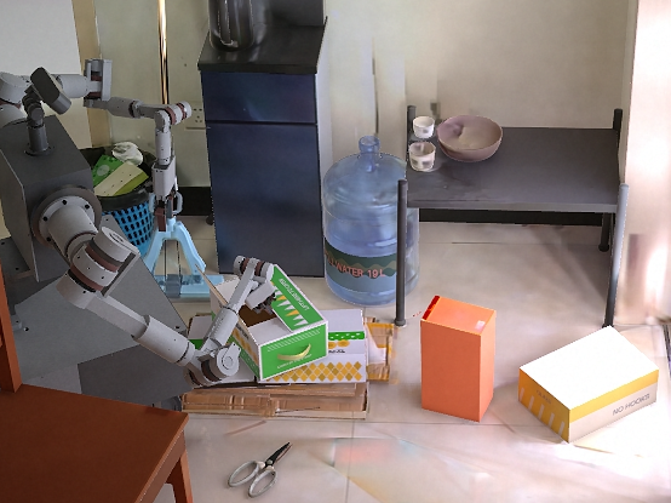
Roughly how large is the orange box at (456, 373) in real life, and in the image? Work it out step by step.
Real span ≈ 31.6 cm
Endpoints: (455, 416), (458, 300)
Span in pixels = sqrt((458 - 455)^2 + (416 - 300)^2) = 116 px
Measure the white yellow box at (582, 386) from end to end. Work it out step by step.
Real span ≈ 33.0 cm
Endpoints: (530, 411), (645, 357)
Span in pixels = sqrt((645 - 530)^2 + (411 - 357)^2) = 127 px
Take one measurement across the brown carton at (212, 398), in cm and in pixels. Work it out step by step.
Real span ≈ 22.7 cm
Endpoints: (182, 397), (268, 400)
Span in pixels = sqrt((268 - 182)^2 + (400 - 397)^2) = 86 px
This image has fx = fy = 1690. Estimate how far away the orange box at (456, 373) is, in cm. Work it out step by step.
Depth = focal length * real span / span in pixels = 1690 * 31.6 / 116 = 460.4 cm
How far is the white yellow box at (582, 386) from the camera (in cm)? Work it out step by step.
Depth = focal length * real span / span in pixels = 1690 * 33.0 / 127 = 439.1 cm
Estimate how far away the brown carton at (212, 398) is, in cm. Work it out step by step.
Depth = focal length * real span / span in pixels = 1690 * 22.7 / 86 = 446.1 cm
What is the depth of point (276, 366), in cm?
442.0
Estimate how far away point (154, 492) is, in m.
3.64
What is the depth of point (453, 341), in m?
4.24
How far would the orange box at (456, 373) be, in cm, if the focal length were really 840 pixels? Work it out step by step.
Depth = focal length * real span / span in pixels = 840 * 31.6 / 116 = 228.8 cm
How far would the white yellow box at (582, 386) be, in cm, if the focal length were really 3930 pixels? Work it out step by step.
Depth = focal length * real span / span in pixels = 3930 * 33.0 / 127 = 1021.2 cm
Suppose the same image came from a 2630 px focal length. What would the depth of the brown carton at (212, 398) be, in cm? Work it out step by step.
Depth = focal length * real span / span in pixels = 2630 * 22.7 / 86 = 694.2 cm
